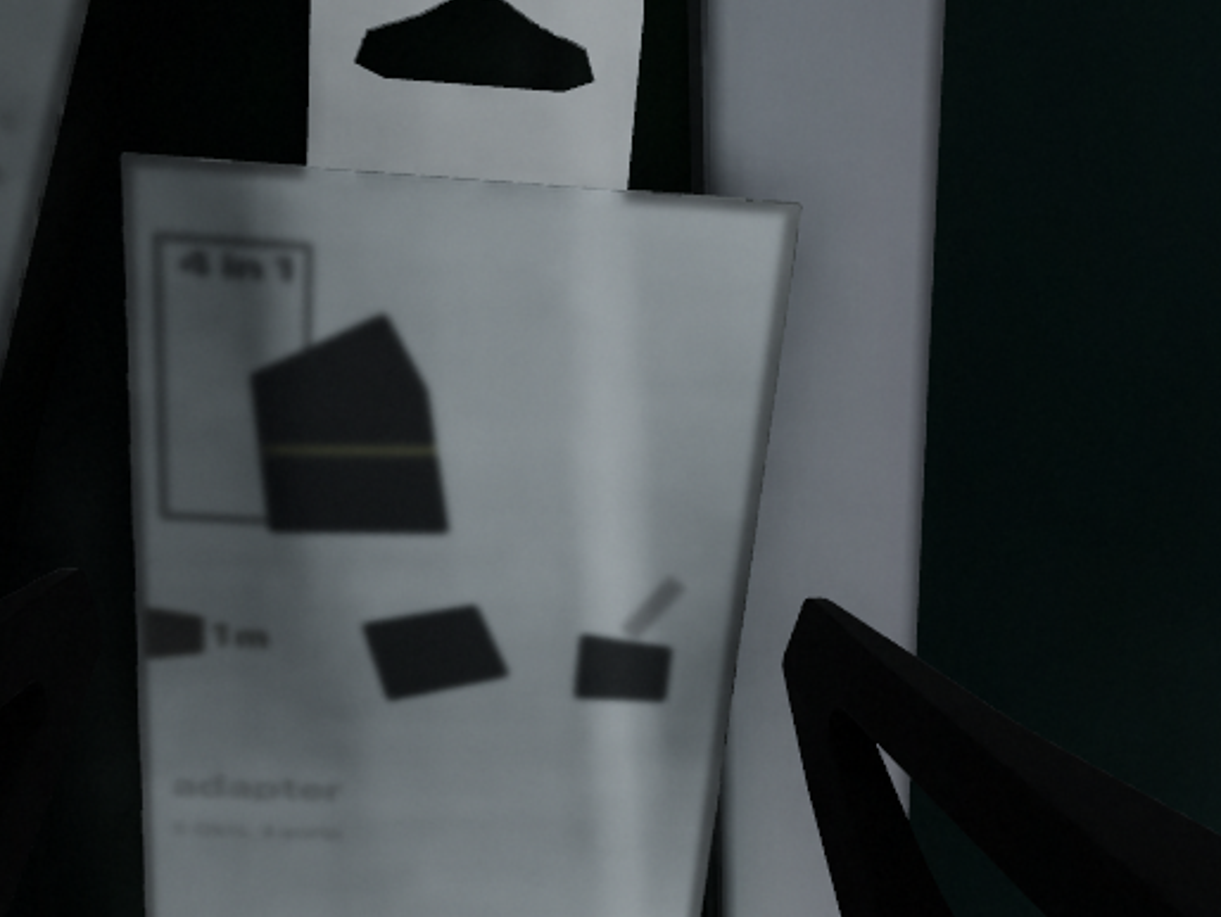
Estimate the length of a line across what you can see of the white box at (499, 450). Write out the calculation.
Physical span ≈ 9.4 cm
Opposite edges: (130, 442), (766, 456)
Apparent span = √((766 - 130)² + (456 - 442)²) = 636 px
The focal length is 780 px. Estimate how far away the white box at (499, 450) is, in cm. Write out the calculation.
Depth = focal length · physical span / apparent span = 780 · 9.4 / 636 = 11.5 cm
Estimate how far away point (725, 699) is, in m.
0.126
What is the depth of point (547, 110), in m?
0.105
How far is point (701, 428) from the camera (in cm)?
11.6
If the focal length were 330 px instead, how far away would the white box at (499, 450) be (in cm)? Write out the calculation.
Depth = focal length · physical span / apparent span = 330 · 9.4 / 636 = 4.9 cm
